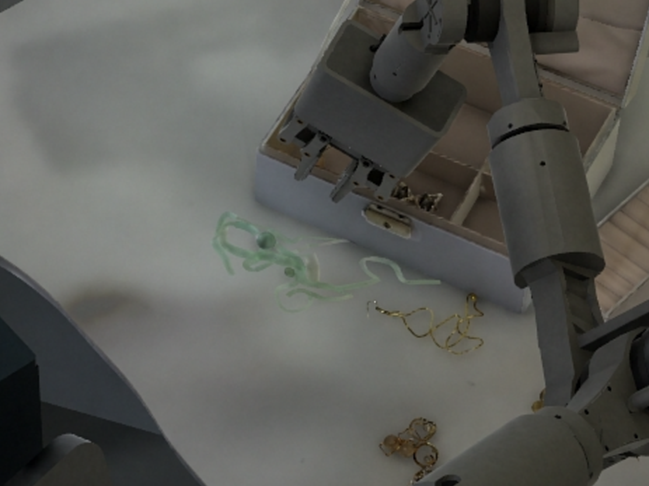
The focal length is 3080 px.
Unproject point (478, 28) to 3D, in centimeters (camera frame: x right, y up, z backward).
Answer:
(9.7, 13.5, -194.0)

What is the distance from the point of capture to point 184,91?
244.2 cm

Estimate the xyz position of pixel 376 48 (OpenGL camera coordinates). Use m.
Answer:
(0.035, 0.131, -2.070)

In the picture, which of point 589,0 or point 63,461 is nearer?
point 63,461

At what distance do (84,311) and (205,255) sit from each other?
105 mm

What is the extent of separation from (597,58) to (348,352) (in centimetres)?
30.4

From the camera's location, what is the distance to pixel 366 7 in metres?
2.42

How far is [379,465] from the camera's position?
7.316 ft

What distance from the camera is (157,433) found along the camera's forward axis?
10.277 feet

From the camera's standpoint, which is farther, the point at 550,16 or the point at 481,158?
the point at 481,158

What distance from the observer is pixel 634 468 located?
2.24 m

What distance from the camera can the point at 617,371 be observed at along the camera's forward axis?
5.831 feet

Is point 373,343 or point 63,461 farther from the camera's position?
point 373,343

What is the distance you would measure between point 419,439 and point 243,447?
12.9 centimetres

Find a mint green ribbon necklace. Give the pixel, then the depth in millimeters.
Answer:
[297, 272], 2323 millimeters

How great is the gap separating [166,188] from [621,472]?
1.389 feet

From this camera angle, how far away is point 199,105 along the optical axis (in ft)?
7.99

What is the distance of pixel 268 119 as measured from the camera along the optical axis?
242.8 centimetres
